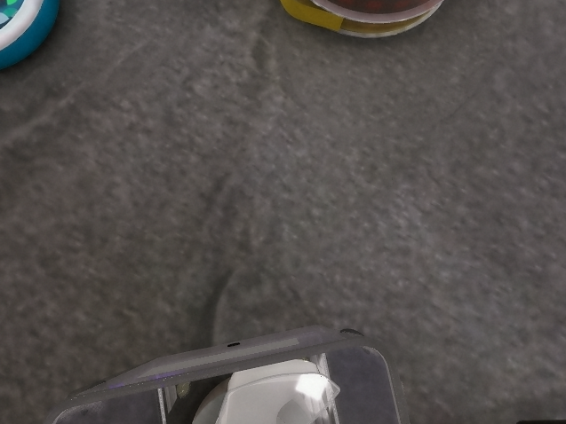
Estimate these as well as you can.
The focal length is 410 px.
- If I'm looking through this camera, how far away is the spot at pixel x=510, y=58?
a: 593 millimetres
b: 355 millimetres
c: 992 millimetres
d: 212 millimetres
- d
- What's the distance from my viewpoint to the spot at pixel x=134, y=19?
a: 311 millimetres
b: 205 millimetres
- b
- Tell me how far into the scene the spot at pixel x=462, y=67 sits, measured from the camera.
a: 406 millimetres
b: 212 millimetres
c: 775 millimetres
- b
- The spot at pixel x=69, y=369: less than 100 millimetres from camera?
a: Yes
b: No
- b
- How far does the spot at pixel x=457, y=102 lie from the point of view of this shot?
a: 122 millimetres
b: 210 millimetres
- b
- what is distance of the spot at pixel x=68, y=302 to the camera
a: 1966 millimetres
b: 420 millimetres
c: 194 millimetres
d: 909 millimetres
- c
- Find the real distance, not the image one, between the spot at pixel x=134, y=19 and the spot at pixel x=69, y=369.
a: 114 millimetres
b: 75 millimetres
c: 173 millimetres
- c
